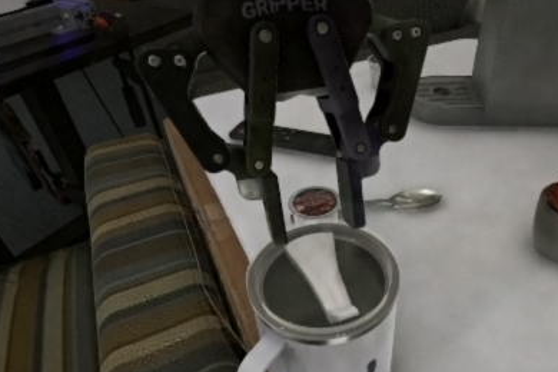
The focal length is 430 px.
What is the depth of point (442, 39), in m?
1.001
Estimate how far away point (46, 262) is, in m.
0.759
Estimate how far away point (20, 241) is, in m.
1.450
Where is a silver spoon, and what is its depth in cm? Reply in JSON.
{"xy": [398, 201], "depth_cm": 45.7}
